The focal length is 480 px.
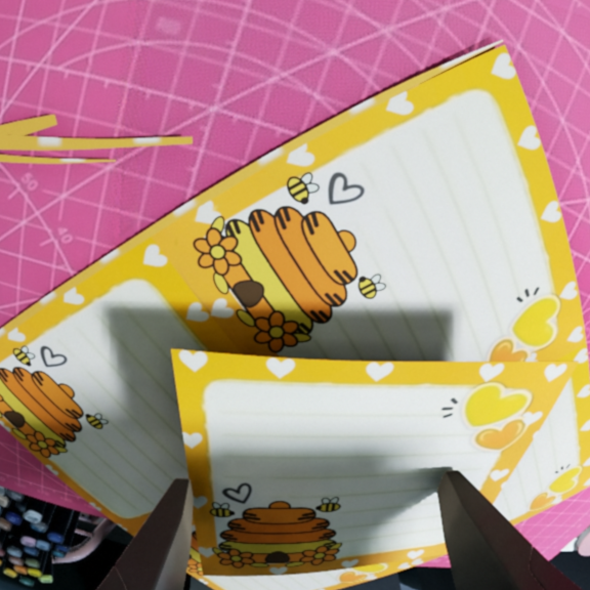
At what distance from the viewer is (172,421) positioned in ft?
0.46

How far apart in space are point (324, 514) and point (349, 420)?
39mm

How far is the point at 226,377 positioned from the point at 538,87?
0.334ft

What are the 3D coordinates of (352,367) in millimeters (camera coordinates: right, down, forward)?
(13, 15, 102)

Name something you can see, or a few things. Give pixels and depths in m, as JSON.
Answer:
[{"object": "yellow note", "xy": [321, 462], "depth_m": 0.122}]

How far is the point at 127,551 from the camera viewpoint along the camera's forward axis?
0.301 ft

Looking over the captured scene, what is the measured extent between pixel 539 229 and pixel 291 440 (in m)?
0.09

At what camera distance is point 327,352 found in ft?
0.43

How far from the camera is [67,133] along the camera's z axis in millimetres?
98

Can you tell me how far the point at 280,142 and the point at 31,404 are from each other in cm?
11.2

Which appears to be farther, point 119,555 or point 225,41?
point 119,555

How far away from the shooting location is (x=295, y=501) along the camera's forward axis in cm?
12.8

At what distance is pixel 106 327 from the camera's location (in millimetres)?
123

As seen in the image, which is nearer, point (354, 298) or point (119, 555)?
point (354, 298)

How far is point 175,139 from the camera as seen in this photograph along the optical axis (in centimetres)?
9.8

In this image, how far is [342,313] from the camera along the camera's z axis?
0.410 ft

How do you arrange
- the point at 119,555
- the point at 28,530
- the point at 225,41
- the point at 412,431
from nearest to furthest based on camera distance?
1. the point at 225,41
2. the point at 412,431
3. the point at 28,530
4. the point at 119,555

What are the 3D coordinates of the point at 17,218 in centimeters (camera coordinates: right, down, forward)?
(-7.0, -2.0, 10.6)
